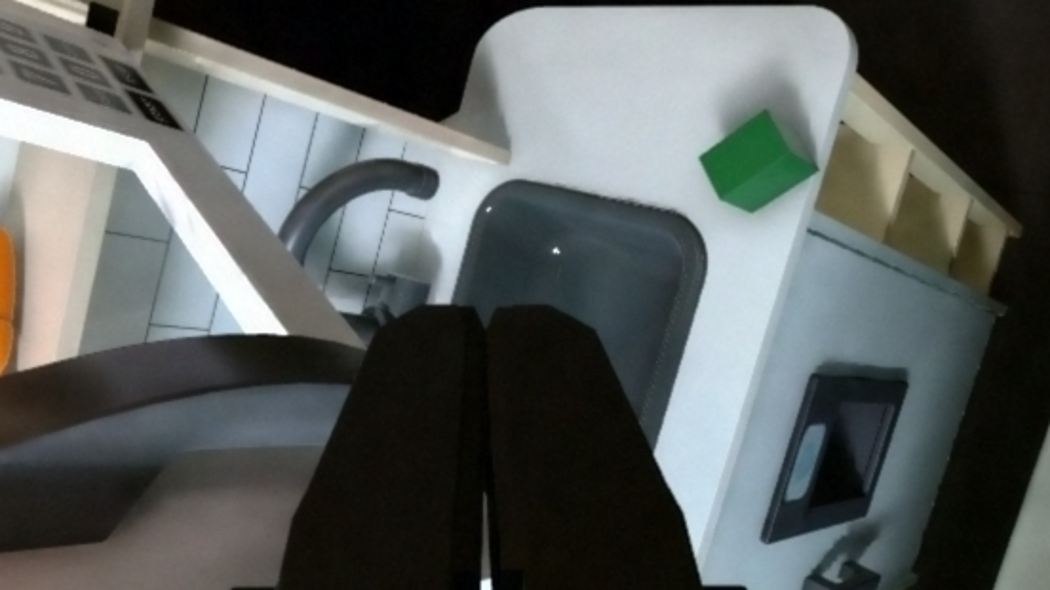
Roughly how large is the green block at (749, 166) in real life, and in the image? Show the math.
Real size ≈ 5.0 cm
Edge pixels: (713, 190), (799, 135)
Apparent size = √((799 − 713)² + (190 − 135)²) = 102 px
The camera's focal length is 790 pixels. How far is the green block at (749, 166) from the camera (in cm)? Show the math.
Distance = focal length × real size ÷ apparent size = 790 × 5.0 ÷ 102 = 38.7 cm
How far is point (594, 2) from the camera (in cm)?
119.7
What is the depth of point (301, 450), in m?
0.15
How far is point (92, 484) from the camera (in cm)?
9.9
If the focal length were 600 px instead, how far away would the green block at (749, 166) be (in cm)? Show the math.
Distance = focal length × real size ÷ apparent size = 600 × 5.0 ÷ 102 = 29.4 cm
